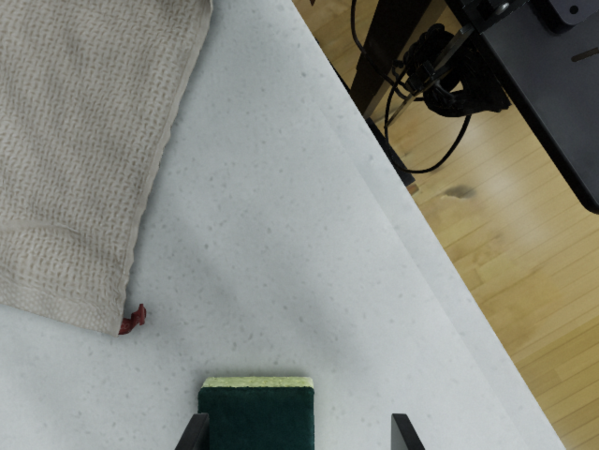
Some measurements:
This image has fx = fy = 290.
Does pixel (135, 269) sit on the left-hand side of the gripper in this picture? Write 1 for yes and 0 for no. -> 1
Does pixel (141, 160) sit on the left-hand side of the gripper in this picture? Write 1 for yes and 0 for no. -> 1
Does pixel (240, 45) sit on the left-hand side of the gripper in this picture? Write 1 for yes and 0 for no. -> 1
if the hand moves 6 centimeters straight ahead, does it still fall short of pixel (135, 269)
Write 1 for yes and 0 for no. -> 0
What's the end-effector-frame vertical offset between the gripper's line and pixel (135, 269)? Use cm. Roughly is fine. -> 7 centimeters up.
